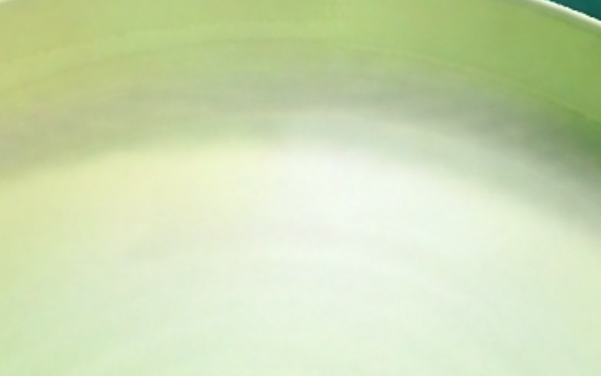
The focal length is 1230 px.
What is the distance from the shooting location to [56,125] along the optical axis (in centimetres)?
19.2

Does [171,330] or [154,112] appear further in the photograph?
[154,112]

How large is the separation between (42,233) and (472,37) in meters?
0.071

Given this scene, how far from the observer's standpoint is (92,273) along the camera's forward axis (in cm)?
17.8

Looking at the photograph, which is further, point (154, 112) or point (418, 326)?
point (154, 112)

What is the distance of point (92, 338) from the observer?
172mm

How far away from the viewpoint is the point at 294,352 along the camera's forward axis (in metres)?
0.171

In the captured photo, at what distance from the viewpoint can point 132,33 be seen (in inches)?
7.51

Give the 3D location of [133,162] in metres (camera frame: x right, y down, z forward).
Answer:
(-0.026, -0.004, 0.189)

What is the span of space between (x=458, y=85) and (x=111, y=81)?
54 mm

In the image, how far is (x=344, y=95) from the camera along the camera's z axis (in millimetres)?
195

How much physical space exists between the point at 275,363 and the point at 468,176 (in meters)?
0.042

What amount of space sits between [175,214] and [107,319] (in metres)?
0.019

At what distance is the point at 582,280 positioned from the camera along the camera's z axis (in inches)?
6.92

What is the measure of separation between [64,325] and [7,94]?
0.039 m

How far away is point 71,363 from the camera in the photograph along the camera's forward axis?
0.559ft

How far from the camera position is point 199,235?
0.595 ft

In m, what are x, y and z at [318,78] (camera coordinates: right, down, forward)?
(0.003, -0.017, 0.195)

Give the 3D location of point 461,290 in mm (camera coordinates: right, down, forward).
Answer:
(23, 15, 175)
